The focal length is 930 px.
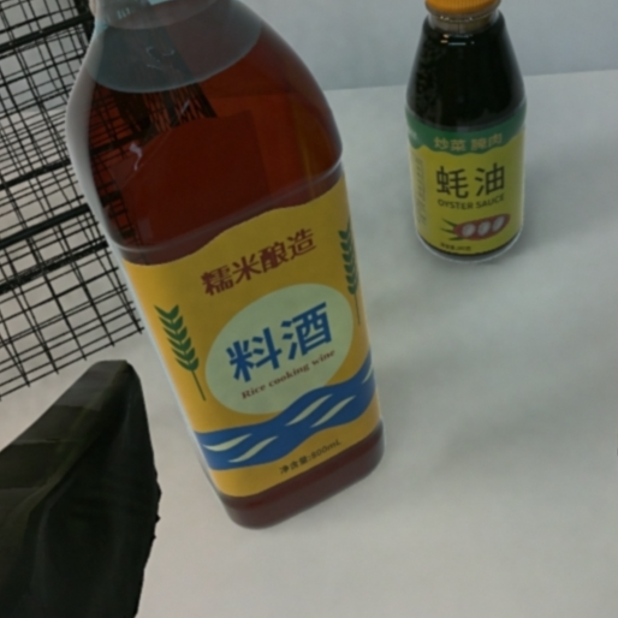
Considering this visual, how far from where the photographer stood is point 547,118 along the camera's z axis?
53.6 centimetres

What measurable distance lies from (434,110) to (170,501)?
8.05 inches

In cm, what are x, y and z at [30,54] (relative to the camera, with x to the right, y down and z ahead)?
(-17.4, -15.9, 58.5)

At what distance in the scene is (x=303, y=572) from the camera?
0.369m

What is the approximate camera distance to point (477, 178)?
422mm

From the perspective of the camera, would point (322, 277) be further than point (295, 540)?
No

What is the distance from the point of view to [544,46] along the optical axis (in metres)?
0.551

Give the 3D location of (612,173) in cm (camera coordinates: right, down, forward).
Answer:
(16.4, -7.3, 49.7)

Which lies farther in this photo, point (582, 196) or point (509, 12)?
point (509, 12)

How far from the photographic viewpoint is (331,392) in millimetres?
338

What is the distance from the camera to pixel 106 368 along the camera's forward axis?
0.116m

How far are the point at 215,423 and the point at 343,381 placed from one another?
49mm

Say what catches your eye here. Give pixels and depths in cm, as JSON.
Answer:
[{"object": "small dark seasoning bottle", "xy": [477, 122], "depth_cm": 40.1}, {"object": "brown cooking wine bottle", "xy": [248, 150], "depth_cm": 25.3}]

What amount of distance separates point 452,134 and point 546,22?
0.587 feet

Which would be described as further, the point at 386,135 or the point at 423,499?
the point at 386,135

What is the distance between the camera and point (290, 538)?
380 millimetres

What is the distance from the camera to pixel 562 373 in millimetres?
415

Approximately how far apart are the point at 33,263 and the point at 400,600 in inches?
11.08
